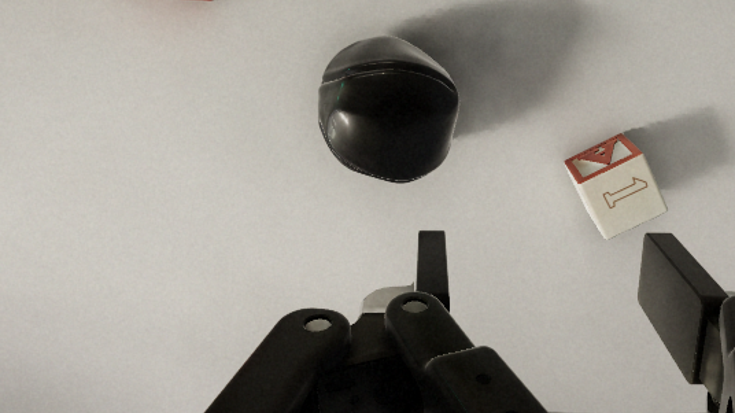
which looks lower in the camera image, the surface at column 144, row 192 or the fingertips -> The fingertips.
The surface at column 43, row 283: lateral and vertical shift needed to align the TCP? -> Left 22.2 centimetres, down 7.1 centimetres.
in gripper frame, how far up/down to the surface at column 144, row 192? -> Down 2.3 centimetres.
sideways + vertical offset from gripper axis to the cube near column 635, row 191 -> Right 5.6 centimetres, down 1.3 centimetres.
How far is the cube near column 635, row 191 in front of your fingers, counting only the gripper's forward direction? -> About 8.9 centimetres.
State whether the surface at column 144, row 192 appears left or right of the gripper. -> Left.
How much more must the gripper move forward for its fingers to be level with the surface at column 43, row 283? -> About 11.8 centimetres.
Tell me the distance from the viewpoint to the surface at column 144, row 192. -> About 28.9 centimetres.
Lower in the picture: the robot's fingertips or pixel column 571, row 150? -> The robot's fingertips.
